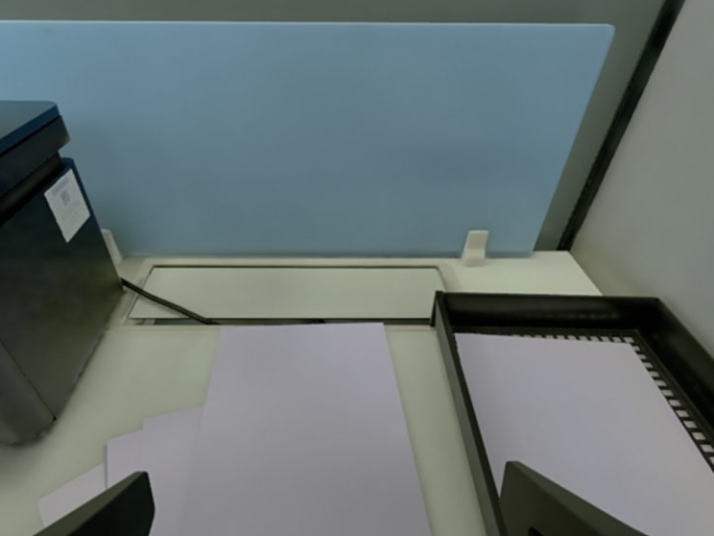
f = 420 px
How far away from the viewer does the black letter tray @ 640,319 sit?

55.5 centimeters.

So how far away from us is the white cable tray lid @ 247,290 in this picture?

58.8 centimeters.

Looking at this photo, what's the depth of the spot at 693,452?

42.2 centimeters.

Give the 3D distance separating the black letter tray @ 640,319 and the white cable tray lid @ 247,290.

51.7 centimeters.

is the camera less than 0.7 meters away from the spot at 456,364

Yes.

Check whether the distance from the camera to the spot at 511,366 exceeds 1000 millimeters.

No.

